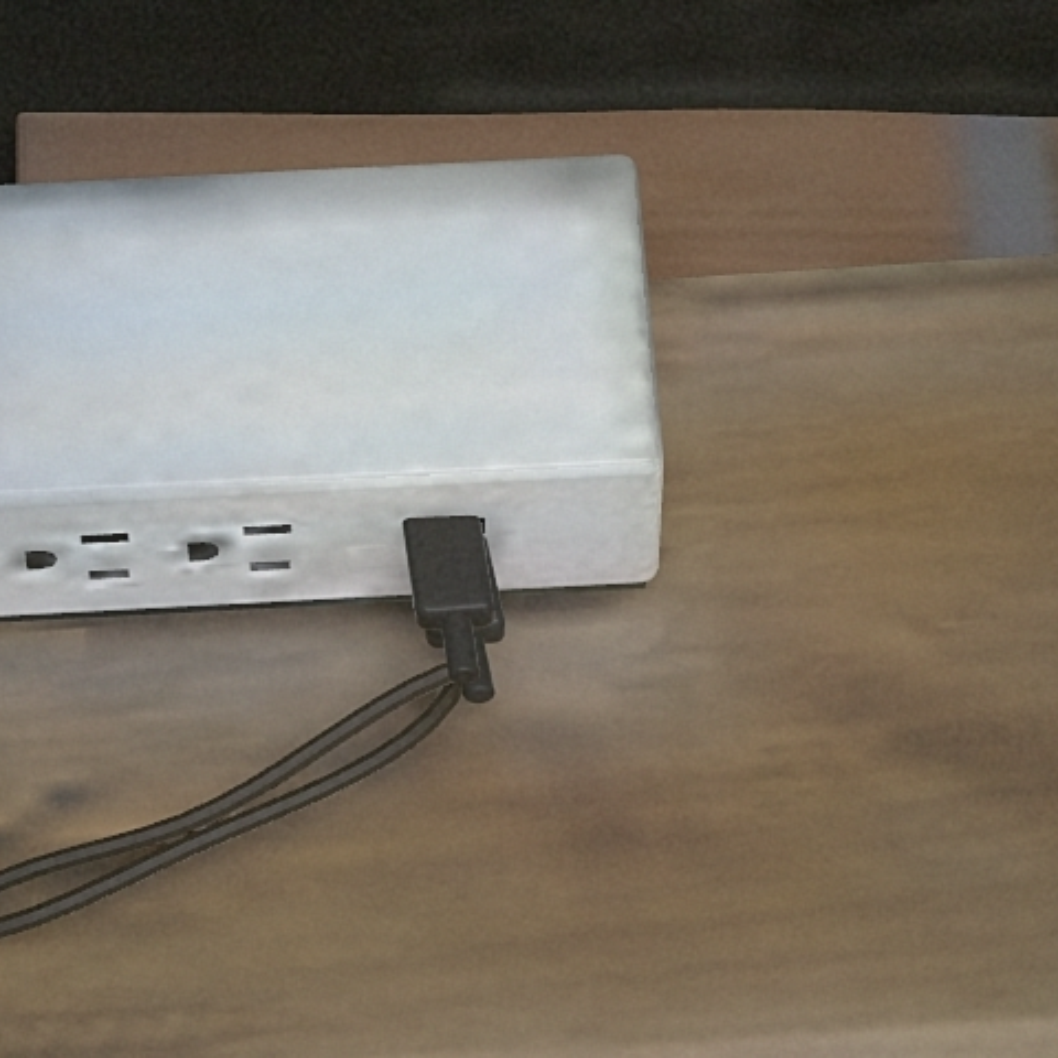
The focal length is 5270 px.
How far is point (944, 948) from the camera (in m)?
0.96
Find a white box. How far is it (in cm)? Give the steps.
Location: (303, 329)
Endpoints: (264, 172), (286, 608)
Size in pixels = √((286 - 264)² + (608 - 172)²) = 437 px
Real size ≈ 8.2 cm
Distance from the camera = focal length · real size / size in pixels = 5270 · 8.2 / 437 = 98.9 cm
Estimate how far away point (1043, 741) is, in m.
0.99
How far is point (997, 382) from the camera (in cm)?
102.9
